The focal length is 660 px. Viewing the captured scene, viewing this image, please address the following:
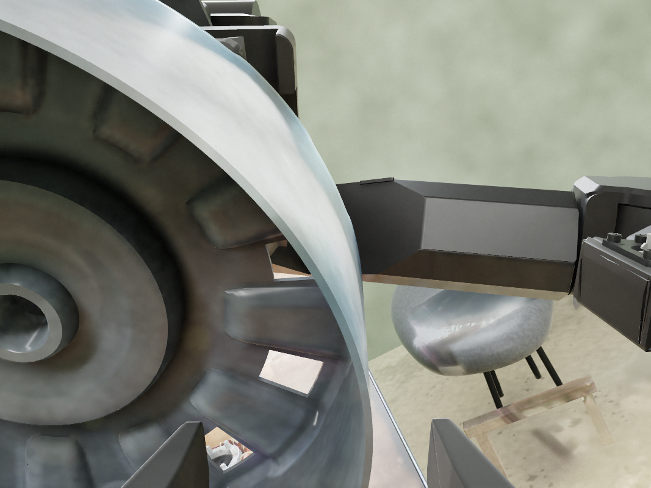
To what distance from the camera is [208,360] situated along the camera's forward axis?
149 millimetres

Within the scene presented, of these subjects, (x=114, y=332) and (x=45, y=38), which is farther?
(x=114, y=332)

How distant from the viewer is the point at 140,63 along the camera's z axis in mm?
83

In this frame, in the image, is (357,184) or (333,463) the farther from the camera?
(357,184)

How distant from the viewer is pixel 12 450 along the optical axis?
0.163m

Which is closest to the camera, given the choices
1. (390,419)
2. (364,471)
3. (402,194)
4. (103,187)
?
(364,471)

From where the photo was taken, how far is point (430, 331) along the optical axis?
2047 mm

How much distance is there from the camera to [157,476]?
0.088m

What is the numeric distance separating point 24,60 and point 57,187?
0.075ft

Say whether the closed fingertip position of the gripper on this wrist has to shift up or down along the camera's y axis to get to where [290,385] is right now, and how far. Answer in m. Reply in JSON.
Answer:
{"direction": "down", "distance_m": 0.170}

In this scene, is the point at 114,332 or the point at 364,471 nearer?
the point at 364,471

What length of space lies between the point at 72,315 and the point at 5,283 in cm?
1.4

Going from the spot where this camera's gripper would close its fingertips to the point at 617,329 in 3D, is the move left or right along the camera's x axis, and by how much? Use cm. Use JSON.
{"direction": "right", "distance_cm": 14.7}

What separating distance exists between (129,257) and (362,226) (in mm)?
459

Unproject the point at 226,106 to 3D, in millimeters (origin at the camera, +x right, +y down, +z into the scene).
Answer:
(-14, -19, 92)

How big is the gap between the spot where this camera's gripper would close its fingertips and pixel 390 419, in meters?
0.657

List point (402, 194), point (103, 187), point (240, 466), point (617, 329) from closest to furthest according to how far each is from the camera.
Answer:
point (103, 187) → point (240, 466) → point (617, 329) → point (402, 194)

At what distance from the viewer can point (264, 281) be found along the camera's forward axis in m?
0.139

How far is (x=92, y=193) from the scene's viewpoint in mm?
125

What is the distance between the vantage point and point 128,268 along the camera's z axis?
0.129 m

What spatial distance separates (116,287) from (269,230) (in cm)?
3.3

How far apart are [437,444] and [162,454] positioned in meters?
0.041

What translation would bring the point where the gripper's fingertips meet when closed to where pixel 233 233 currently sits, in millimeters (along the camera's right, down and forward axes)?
(-17, -37, 18)

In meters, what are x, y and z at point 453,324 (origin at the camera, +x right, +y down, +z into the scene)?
(0.386, 0.244, 1.998)

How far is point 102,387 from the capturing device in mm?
144

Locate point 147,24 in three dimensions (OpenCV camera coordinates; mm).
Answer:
(-25, -32, 95)

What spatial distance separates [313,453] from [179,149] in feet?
0.239
